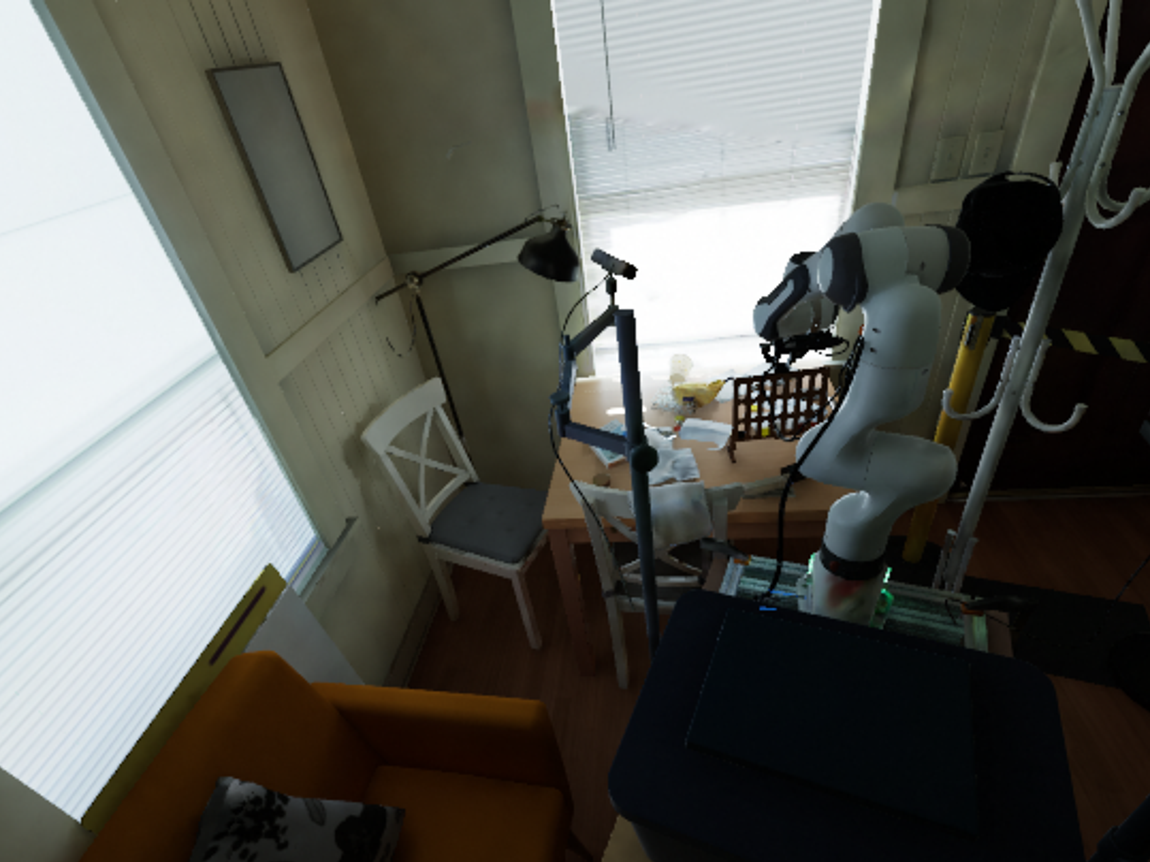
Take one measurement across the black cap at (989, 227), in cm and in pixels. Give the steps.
Real size ≈ 18.8 cm
Edge pixels: (960, 209), (1042, 261)
Size in the image = √((1042 − 960)² + (261 − 209)²) = 97 px
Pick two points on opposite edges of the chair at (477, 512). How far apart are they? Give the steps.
Real size ≈ 104.7 cm
Edge pixels: (416, 387), (541, 642)
Size in the image = √((541 − 416)² + (642 − 387)²) = 284 px
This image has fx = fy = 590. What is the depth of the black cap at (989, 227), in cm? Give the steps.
Depth = focal length × real size / size in the image = 590 × 18.8 / 97 = 114.4 cm
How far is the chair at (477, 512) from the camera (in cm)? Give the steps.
Depth = focal length × real size / size in the image = 590 × 104.7 / 284 = 217.5 cm
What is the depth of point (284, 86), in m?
1.634
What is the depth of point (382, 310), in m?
2.173
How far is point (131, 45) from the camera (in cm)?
118.2
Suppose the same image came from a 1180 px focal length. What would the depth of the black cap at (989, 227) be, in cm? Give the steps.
Depth = focal length × real size / size in the image = 1180 × 18.8 / 97 = 228.7 cm
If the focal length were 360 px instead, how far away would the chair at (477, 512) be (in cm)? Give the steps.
Depth = focal length × real size / size in the image = 360 × 104.7 / 284 = 132.7 cm
